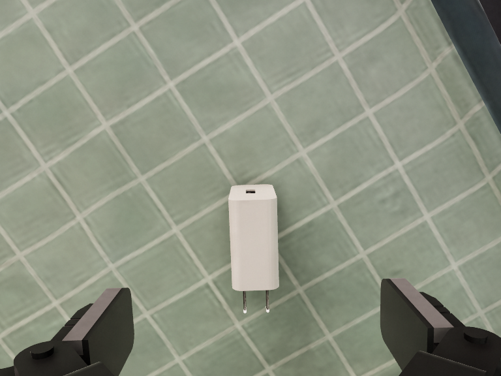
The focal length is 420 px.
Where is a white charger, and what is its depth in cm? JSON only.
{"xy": [259, 269], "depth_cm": 22.1}
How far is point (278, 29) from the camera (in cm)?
25.0
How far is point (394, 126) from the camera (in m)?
0.26
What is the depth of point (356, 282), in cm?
27.7
